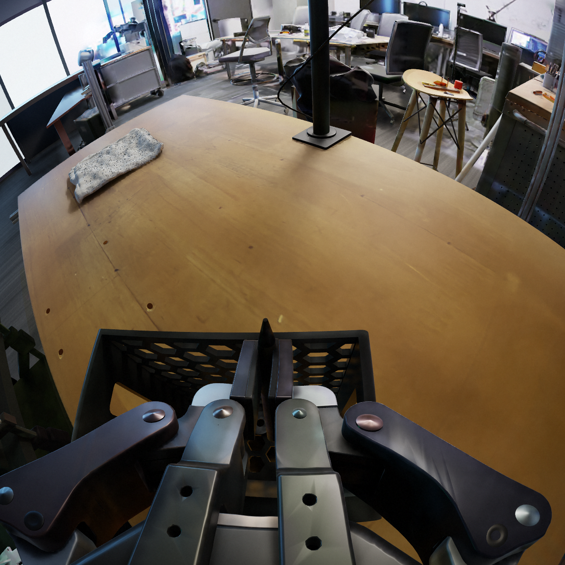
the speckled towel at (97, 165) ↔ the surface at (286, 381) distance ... 0.645m.
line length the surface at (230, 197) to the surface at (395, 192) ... 0.236m.
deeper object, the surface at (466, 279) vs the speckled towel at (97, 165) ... The speckled towel at (97, 165).
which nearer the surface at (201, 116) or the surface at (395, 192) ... The surface at (395, 192).
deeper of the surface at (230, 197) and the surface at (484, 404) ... The surface at (230, 197).
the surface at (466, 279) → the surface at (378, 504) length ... 0.298m.
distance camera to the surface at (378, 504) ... 0.061m.
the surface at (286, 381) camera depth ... 0.089m.
